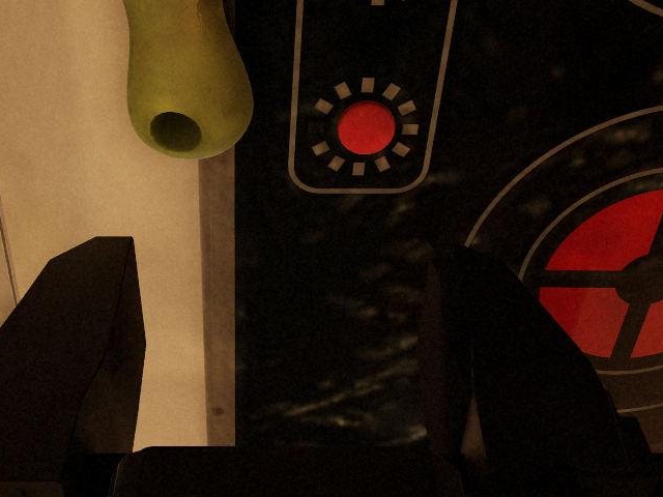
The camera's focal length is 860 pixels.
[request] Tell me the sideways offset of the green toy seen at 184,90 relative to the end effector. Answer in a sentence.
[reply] To be in line with the green toy seen at 184,90, the fingertips should slide 16 millimeters left.
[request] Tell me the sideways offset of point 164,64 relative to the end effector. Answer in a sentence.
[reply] To be in line with point 164,64, the fingertips should slide 19 millimeters left.
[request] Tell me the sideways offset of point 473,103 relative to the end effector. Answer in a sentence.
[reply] To be in line with point 473,103, the fingertips should slide 39 millimeters right.
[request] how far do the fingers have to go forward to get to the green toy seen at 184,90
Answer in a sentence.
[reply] For the fingertips to be even with the green toy seen at 184,90, the arm must advance 24 millimeters.
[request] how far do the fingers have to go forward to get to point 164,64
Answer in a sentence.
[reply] Along the tool axis, point 164,64 sits beyond the tool tip by 25 millimeters.
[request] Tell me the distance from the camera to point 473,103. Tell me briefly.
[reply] The camera is separated from point 473,103 by 170 millimeters.
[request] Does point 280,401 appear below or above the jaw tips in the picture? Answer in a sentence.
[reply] Point 280,401 appears below the jaw tips in the picture.
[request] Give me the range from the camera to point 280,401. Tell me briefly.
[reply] The camera is separated from point 280,401 by 220 millimeters.
